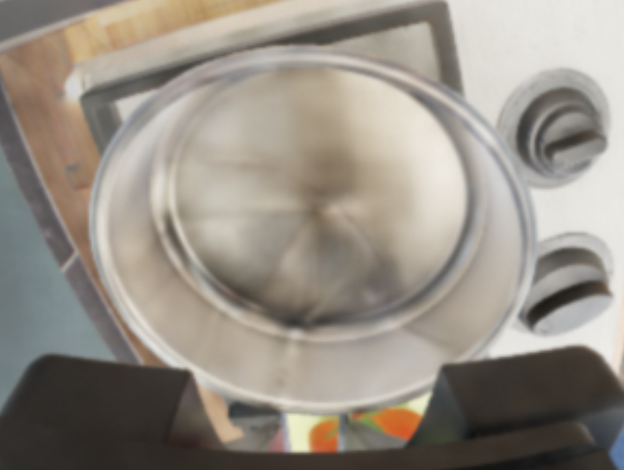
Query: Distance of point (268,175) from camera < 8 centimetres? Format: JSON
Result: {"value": false}
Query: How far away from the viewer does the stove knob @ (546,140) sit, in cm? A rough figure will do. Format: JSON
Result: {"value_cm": 15}
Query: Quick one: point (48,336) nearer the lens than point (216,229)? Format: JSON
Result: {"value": false}
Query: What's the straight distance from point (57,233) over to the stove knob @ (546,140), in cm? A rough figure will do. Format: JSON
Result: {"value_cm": 21}
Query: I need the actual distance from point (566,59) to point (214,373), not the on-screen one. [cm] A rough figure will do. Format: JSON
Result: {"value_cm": 16}
